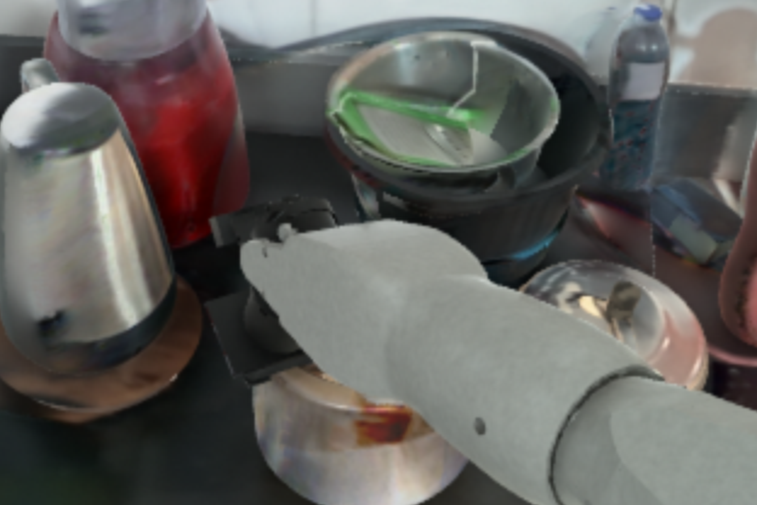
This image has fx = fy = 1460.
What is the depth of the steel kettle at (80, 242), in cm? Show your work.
True size ≈ 27.3 cm
Endpoints: (61, 83), (97, 373)
Size in the image = √((97 - 61)² + (373 - 83)²) = 292 px
Distance = focal length · true size / size in the image = 1460 · 27.3 / 292 = 136.5 cm
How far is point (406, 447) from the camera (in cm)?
119.3
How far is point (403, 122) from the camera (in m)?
1.491
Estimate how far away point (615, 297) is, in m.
1.380
